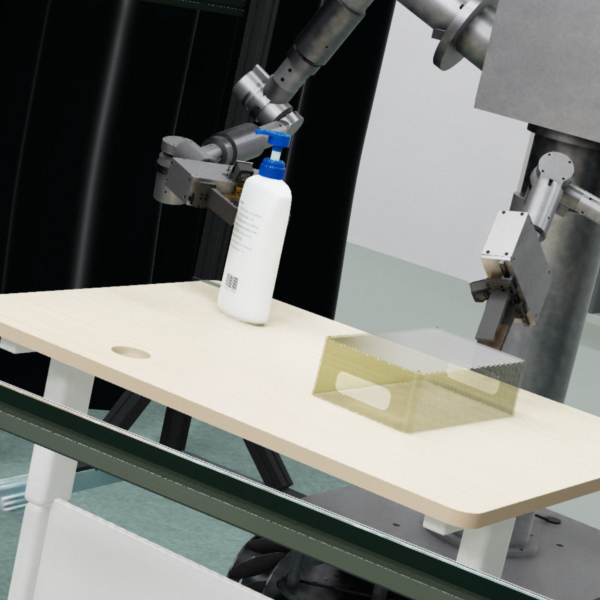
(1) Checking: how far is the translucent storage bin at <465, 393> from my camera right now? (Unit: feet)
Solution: Around 7.5 ft
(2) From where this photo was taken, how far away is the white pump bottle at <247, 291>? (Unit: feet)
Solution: Around 8.5 ft
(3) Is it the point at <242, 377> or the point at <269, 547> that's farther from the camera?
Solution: The point at <269, 547>
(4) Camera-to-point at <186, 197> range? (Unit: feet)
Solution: Around 8.7 ft
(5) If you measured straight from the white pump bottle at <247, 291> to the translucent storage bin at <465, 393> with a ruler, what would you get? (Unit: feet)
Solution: Around 1.4 ft
